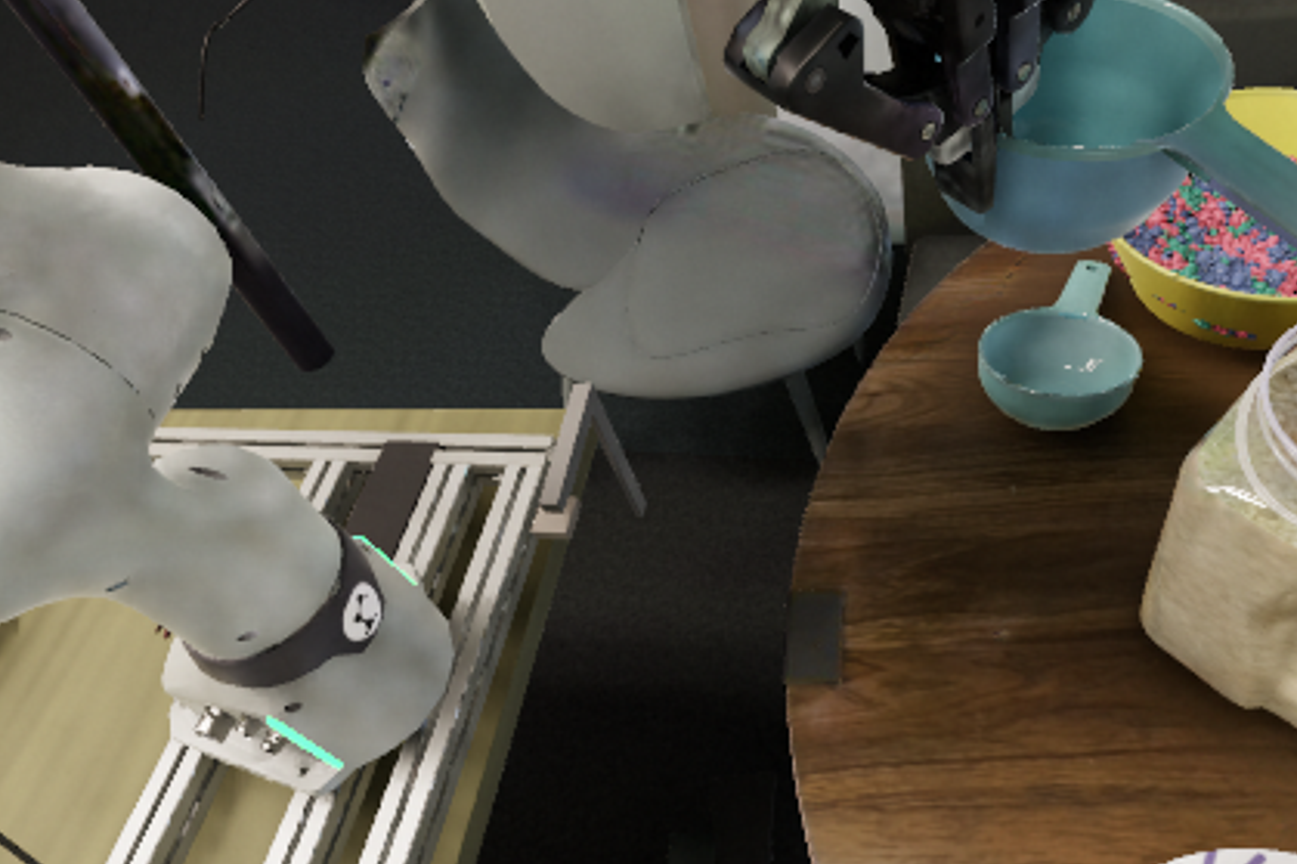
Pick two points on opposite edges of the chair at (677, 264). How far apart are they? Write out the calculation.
Actual span ≈ 95.3 cm
Endpoints: (408, 140), (869, 353)
Span in pixels = √((869 − 408)² + (353 − 140)²) = 508 px
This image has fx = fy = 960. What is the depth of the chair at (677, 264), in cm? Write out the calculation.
Distance = focal length × actual span ÷ span in pixels = 960 × 95.3 ÷ 508 = 180.1 cm
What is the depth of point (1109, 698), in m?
0.420
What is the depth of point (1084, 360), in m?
0.525
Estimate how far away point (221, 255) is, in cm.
52.1
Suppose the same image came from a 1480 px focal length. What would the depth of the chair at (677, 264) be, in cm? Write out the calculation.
Distance = focal length × actual span ÷ span in pixels = 1480 × 95.3 ÷ 508 = 277.6 cm
